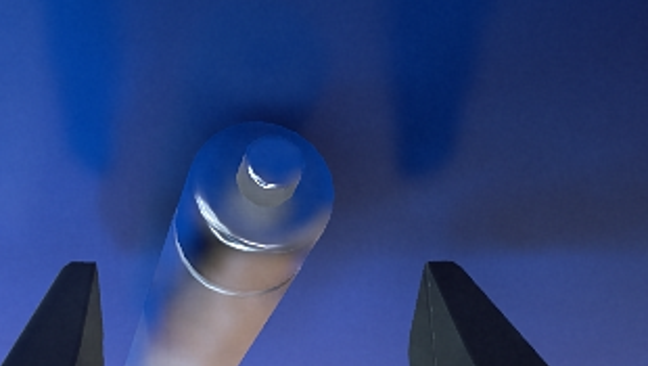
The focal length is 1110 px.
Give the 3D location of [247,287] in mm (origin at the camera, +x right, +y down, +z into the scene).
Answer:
(-7, 9, 96)

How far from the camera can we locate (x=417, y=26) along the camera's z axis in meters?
0.084

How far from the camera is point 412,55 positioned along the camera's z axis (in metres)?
0.088

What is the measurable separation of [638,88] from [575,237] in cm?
3.1

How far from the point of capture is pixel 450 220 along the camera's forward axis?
0.383 ft

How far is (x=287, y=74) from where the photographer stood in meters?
0.089

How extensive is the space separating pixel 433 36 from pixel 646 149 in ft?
0.095

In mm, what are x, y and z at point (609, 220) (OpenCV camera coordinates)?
(29, 4, 119)

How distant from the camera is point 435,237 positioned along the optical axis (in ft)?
0.396

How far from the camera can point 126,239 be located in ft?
0.387

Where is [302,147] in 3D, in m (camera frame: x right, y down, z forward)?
(-0.002, -0.003, 0.094)

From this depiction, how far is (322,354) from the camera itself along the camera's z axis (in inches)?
6.20

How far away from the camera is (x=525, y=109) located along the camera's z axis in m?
0.097

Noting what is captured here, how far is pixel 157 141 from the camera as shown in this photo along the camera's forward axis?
0.322ft
